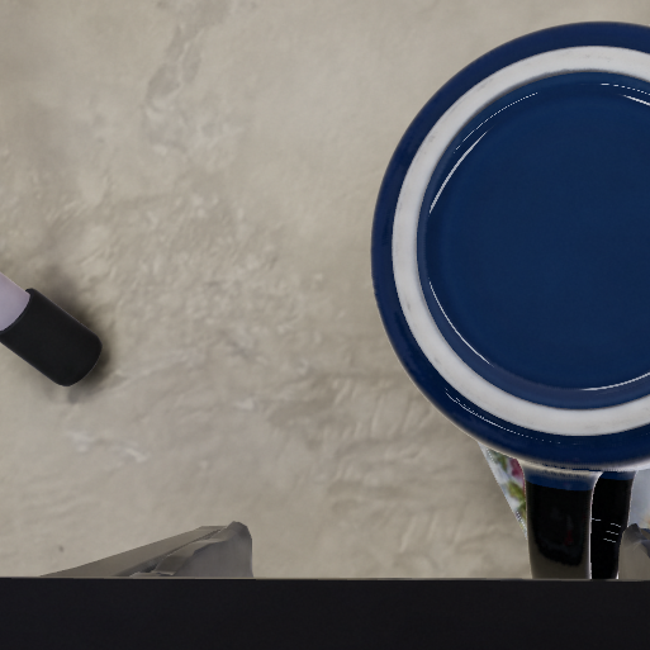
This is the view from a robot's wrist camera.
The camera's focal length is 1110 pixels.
**Question:** Project the fingertip-to-blue mug vector onto the approach axis: how long is it, in centimetres?
**Answer:** 7.8 centimeters

**Question:** Which side would I find the tripod on relative to my fingers, left or right?
**Answer:** Left

**Question:** Along the line the hand is pointing, how far ahead of the fingertips does the tripod lie, in centimetres?
**Answer:** 14.7 centimeters

**Question:** The spot at pixel (124, 412) vs. the spot at pixel (340, 564) — which is nearer the gripper?
**Answer:** The spot at pixel (340, 564)

